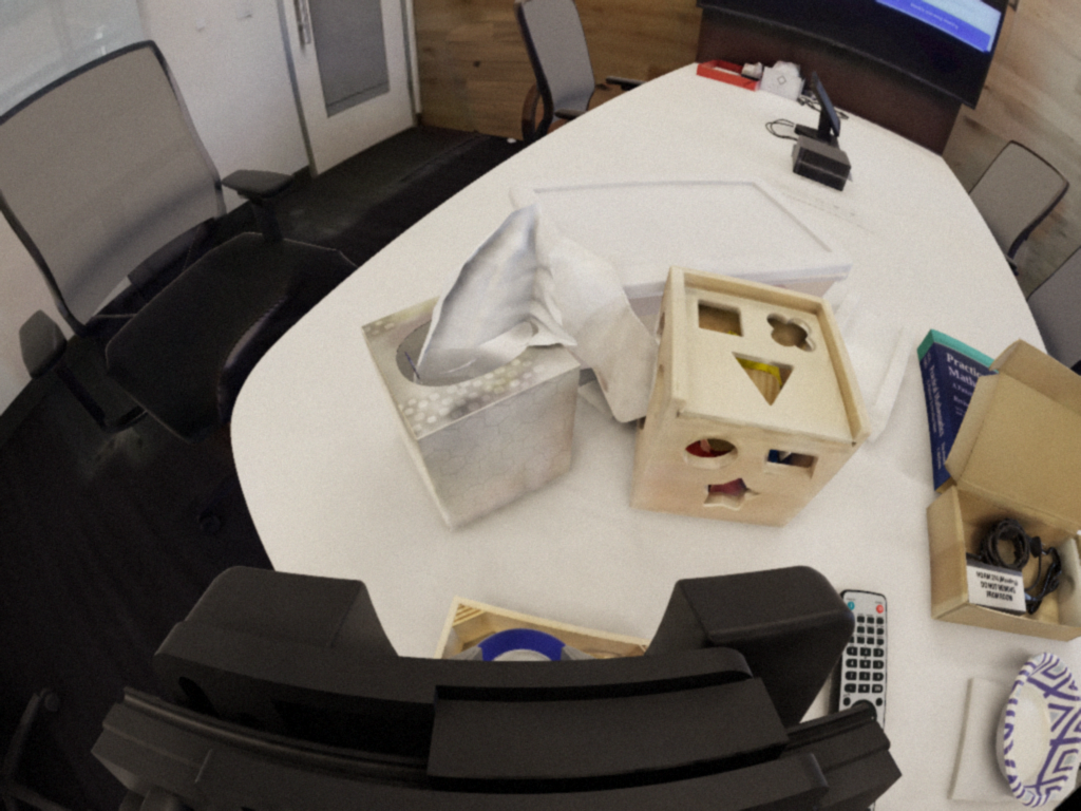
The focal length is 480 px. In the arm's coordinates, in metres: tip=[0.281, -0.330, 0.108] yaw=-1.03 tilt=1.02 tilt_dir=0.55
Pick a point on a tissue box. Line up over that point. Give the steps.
Tissue box: pixel (519, 422)
Where the gripper would land: (519, 661)
Gap right in the image ≈ 0.000 m
Gap up in the image ≈ 0.156 m
Image right, in the arm's axes = (cos(yaw), sin(yaw)) = (cos(-1.03), sin(-1.03)) = (0.515, -0.857)
Image up, in the arm's axes = (-sin(yaw), cos(yaw)) = (0.857, 0.515)
Move = gap right × image right + gap up × image up = 0.000 × (0.515, -0.857) + 0.156 × (0.857, 0.515) = (0.134, 0.080) m
Target = tip + move = (0.281, -0.330) + (0.134, 0.080) = (0.415, -0.250) m
Length of the move = √(0.134² + 0.080²) = 0.156 m
Lined up before the move (within 0.02 m)? 0.156 ≥ 0.02, so no
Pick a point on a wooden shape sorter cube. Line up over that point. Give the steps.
Wooden shape sorter cube: pixel (756, 312)
Where the gripper would land: (519, 661)
Gap right in the image ≈ 0.182 m
Gap up in the image ≈ 0.239 m
Image right, in the arm's axes = (cos(yaw), sin(yaw)) = (cos(-1.03), sin(-1.03)) = (0.515, -0.857)
Image up, in the arm's axes = (-sin(yaw), cos(yaw)) = (0.857, 0.515)
Move = gap right × image right + gap up × image up = 0.182 × (0.515, -0.857) + 0.239 × (0.857, 0.515) = (0.299, -0.033) m
Target = tip + move = (0.281, -0.330) + (0.299, -0.033) = (0.580, -0.363) m
Length of the move = √(0.299² + (-0.033)²) = 0.301 m
Lined up before the move (within 0.02 m)? 0.301 ≥ 0.02, so no
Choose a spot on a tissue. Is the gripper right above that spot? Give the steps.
Tissue: pixel (477, 283)
Where the gripper would land: (519, 661)
Gap right in the image ≈ -0.024 m
Gap up in the image ≈ 0.206 m
Image right, in the arm's axes = (cos(yaw), sin(yaw)) = (cos(-1.03), sin(-1.03)) = (0.515, -0.857)
Image up, in the arm's axes = (-sin(yaw), cos(yaw)) = (0.857, 0.515)
Move = gap right × image right + gap up × image up = -0.024 × (0.515, -0.857) + 0.206 × (0.857, 0.515) = (0.164, 0.127) m
Target = tip + move = (0.281, -0.330) + (0.164, 0.127) = (0.445, -0.203) m
Length of the move = √(0.164² + 0.127²) = 0.207 m
Lined up (within 0.02 m)? 0.207 ≥ 0.02, so no
